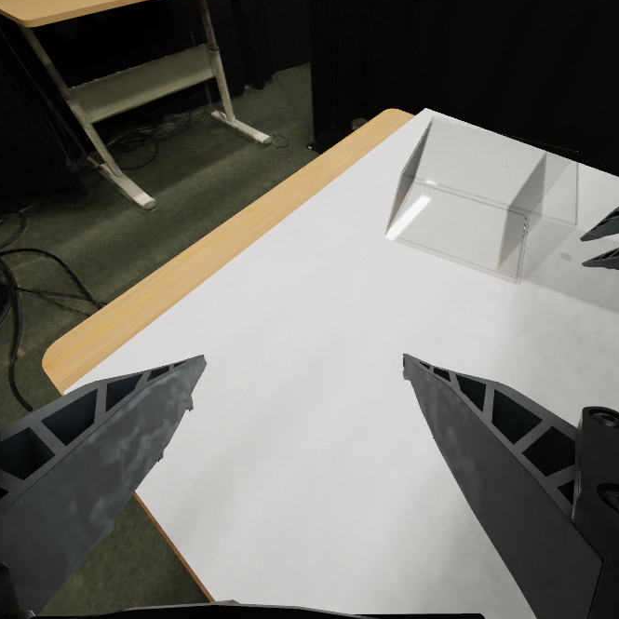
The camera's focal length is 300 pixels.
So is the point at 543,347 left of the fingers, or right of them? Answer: right
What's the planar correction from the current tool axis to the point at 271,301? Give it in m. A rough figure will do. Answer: 0.05 metres left / 0.04 metres down
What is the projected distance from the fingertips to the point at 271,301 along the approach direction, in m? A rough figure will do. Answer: 0.26 metres
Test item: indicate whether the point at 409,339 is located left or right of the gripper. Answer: right
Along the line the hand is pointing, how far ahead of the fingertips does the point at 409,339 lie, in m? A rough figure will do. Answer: 0.22 metres
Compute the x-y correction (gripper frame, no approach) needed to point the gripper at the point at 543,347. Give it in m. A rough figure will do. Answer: 0.27 metres right / 0.08 metres down
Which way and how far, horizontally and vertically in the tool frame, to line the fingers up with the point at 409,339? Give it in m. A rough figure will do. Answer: 0.11 metres right / 0.07 metres down
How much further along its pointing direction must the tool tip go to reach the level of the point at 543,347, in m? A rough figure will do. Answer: 0.21 metres
